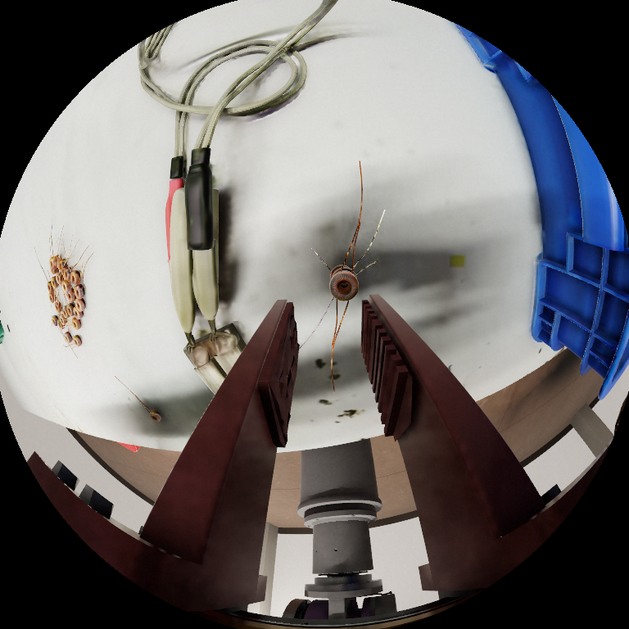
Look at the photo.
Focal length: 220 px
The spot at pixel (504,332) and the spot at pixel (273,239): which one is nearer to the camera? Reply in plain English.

It's the spot at pixel (273,239).

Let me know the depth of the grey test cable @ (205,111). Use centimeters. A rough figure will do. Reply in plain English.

It's 7 cm away.

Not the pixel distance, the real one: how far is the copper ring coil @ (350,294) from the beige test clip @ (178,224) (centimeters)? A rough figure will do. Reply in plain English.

About 9 cm apart.

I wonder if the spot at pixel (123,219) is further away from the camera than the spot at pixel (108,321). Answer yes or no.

no

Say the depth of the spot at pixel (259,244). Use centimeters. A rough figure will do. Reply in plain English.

It's about 11 cm away.

